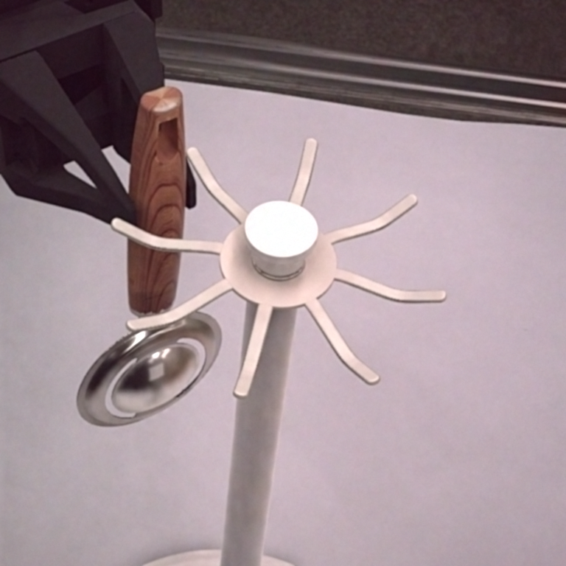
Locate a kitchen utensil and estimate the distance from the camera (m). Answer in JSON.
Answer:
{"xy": [142, 379], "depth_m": 0.657}

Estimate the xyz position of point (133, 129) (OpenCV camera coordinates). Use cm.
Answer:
(-6.3, -6.5, 63.5)

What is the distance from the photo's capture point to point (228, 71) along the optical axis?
78.87 inches

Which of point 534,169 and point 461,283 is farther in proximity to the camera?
point 534,169

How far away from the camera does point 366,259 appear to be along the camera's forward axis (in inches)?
41.75

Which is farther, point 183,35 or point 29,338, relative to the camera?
point 183,35

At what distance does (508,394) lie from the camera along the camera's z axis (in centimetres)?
99.8

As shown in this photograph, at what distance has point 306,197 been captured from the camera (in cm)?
109.2

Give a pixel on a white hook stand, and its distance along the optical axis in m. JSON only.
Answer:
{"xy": [287, 274], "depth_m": 0.509}

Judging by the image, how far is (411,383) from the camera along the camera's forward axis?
1.00 metres

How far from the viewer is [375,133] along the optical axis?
3.735 feet

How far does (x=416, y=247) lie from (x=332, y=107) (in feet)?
0.48

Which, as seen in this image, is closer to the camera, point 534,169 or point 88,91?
point 88,91

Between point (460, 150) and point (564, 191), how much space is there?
3.29 inches

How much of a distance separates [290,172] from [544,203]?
0.19 m

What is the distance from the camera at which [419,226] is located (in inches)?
42.68

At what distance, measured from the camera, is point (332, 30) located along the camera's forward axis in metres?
2.10

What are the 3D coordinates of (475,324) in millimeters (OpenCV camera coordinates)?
(132, 29, 1033)

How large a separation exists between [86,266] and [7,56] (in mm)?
451
